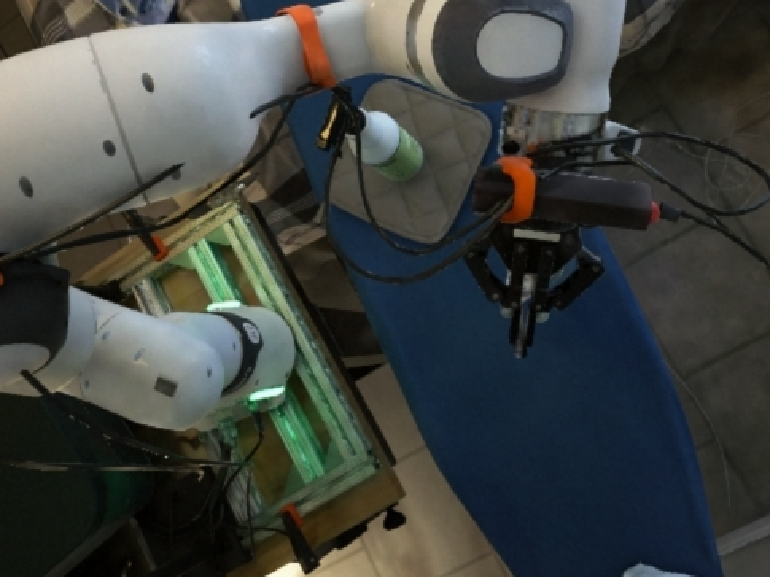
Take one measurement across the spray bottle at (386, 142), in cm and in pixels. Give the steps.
Physical span ≈ 6.5 cm
Opposite edges: (367, 164), (400, 127)
Span in the image = sqrt((400 - 367)^2 + (164 - 127)^2) = 50 px
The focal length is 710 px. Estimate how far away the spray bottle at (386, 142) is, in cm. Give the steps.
Depth = focal length * physical span / span in the image = 710 * 6.5 / 50 = 92.3 cm
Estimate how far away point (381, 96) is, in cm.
105.4
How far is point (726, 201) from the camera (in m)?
1.767
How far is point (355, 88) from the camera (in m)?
1.086
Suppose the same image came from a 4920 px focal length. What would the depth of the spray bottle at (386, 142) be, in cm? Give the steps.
Depth = focal length * physical span / span in the image = 4920 * 6.5 / 50 = 639.6 cm
